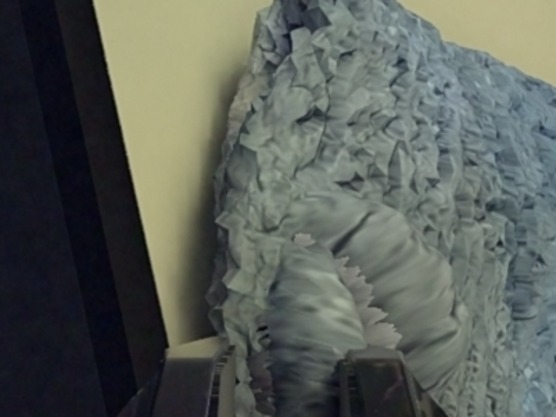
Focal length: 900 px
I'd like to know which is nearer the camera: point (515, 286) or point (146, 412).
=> point (146, 412)
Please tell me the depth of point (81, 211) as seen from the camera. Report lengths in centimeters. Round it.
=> 21
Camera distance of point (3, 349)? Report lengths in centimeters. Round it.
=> 93
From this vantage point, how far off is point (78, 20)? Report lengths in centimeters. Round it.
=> 16
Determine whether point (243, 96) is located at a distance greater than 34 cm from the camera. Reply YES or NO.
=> NO
